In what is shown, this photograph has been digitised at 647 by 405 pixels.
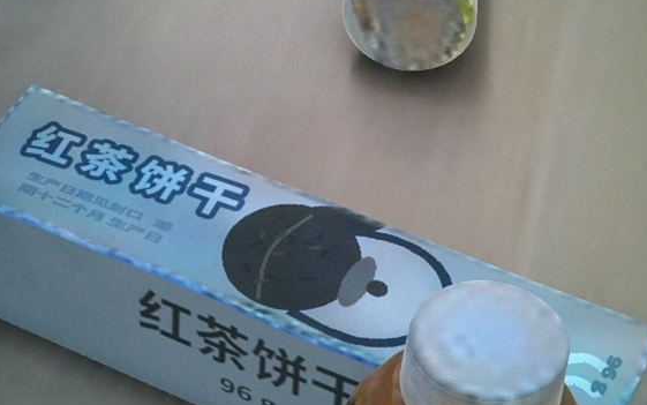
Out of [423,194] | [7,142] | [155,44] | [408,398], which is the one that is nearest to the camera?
[408,398]

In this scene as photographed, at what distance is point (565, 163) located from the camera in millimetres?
767

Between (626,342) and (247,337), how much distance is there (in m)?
0.114

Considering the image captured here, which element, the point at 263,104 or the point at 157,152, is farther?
the point at 263,104

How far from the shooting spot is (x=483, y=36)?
0.814m

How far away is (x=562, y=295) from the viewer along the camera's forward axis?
2.116 feet

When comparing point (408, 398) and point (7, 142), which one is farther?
point (7, 142)

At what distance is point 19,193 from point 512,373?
21.5 centimetres

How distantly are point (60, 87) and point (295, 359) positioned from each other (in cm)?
19.2

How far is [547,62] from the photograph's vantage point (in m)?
0.805

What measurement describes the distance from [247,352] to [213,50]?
7.30 inches

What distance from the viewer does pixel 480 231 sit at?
741 millimetres

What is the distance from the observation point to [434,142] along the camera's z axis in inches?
30.36

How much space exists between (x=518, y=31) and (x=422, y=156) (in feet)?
0.266

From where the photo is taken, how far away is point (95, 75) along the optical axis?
2.584 ft

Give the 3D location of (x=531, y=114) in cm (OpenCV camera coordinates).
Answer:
(7.7, -3.2, 78.4)

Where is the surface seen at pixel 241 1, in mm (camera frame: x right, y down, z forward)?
(-32, -78, 822)

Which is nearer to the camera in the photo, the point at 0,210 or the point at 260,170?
the point at 0,210

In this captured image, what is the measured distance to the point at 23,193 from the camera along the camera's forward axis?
664 millimetres

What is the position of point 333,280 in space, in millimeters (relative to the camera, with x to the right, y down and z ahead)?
(3, 24, 645)

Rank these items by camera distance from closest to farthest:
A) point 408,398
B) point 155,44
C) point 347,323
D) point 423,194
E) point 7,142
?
point 408,398
point 347,323
point 7,142
point 423,194
point 155,44

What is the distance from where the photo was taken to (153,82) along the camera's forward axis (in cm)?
78.6

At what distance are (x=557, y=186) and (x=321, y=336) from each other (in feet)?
0.529
